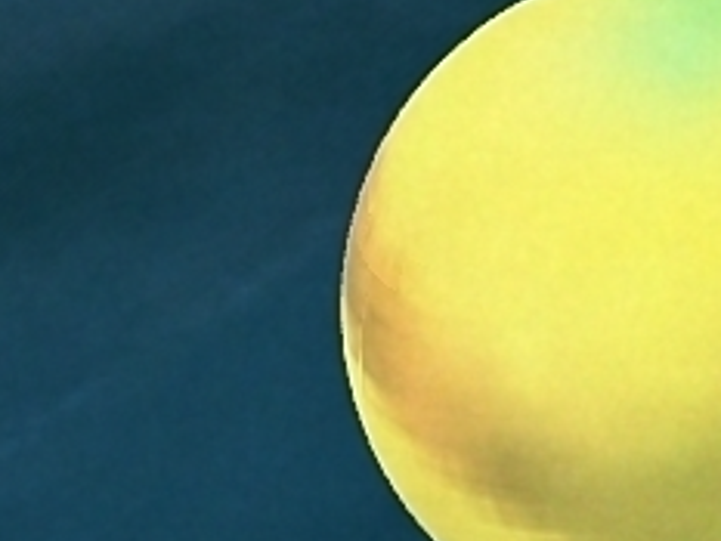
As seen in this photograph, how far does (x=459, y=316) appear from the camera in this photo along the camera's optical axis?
5.97 inches

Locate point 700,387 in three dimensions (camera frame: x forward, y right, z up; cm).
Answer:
(14.5, 2.1, -0.7)

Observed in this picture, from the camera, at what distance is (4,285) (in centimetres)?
26.9

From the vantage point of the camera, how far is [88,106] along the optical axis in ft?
0.985

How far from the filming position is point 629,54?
0.499 ft

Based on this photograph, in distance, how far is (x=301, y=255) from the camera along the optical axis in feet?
0.818

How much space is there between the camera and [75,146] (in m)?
0.292

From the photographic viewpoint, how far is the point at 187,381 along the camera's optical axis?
0.778 ft

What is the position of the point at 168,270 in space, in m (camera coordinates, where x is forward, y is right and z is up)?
(0.257, -0.021, 0.000)

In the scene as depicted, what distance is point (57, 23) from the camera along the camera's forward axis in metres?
0.327

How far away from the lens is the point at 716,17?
154mm
